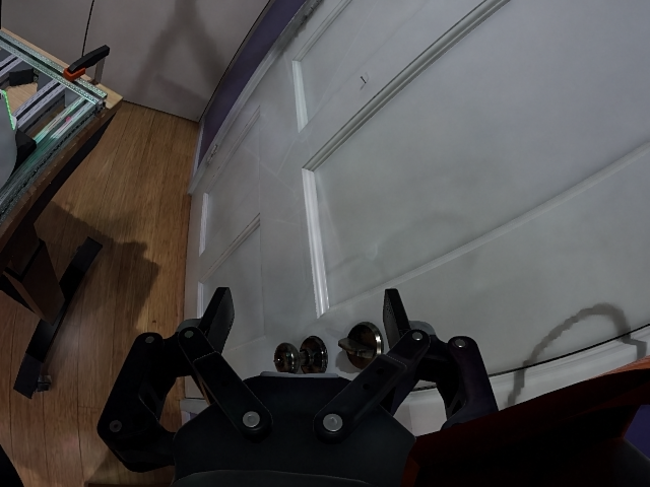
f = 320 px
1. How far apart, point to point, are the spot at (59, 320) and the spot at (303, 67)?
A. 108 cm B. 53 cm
A.
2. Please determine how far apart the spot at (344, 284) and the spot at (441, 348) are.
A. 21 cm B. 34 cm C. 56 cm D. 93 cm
B.
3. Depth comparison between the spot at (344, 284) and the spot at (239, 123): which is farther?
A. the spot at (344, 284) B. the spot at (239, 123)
B.
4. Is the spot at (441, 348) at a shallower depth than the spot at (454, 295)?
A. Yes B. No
A.
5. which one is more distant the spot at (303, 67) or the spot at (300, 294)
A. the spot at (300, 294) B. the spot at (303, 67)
B.
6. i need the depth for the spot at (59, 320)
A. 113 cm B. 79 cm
B.
